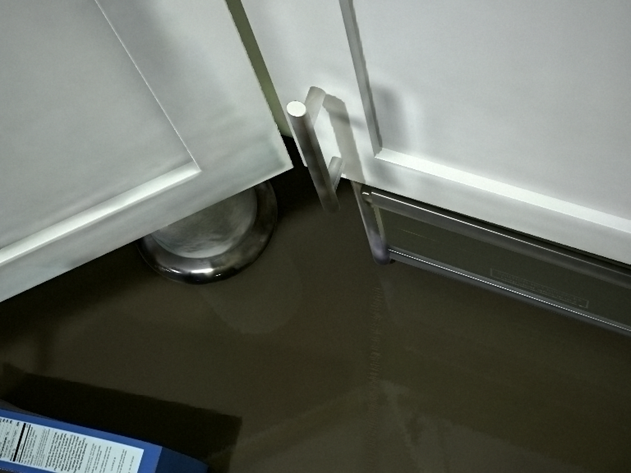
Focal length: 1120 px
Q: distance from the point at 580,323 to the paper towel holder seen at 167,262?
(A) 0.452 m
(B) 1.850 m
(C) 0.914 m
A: A
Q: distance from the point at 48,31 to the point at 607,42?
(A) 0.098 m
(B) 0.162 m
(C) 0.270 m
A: C
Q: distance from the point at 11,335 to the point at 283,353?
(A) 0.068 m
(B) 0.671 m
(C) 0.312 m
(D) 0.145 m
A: C
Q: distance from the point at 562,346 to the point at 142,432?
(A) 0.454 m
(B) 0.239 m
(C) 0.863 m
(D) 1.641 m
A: A
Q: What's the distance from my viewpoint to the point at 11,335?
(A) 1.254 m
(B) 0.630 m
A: A
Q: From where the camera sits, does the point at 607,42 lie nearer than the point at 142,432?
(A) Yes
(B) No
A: A
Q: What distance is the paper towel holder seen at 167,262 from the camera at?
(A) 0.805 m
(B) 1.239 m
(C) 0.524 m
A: B
